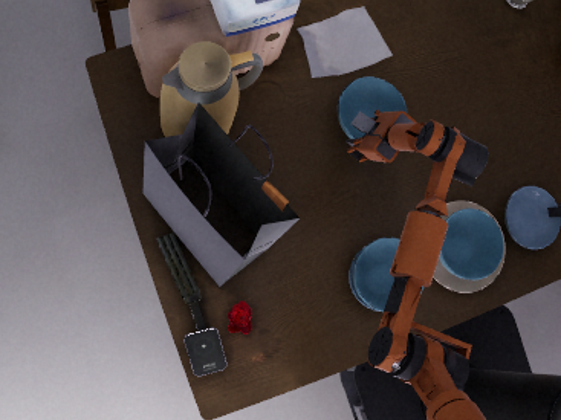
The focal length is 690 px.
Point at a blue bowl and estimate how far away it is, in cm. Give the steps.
Position in the image: (477, 246)
Endpoints: (467, 279), (478, 209)
Apparent size = sqrt((478 - 467)^2 + (279 - 209)^2) = 71 px
Actual size ≈ 14.1 cm
Depth = focal length * actual size / apparent size = 690 * 14.1 / 71 = 137.0 cm
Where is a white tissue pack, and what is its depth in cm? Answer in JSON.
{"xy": [234, 2], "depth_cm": 108.9}
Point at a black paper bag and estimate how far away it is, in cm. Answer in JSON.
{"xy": [228, 174], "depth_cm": 118.5}
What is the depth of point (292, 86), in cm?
139.1
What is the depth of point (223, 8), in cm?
109.2
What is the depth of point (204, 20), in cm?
114.4
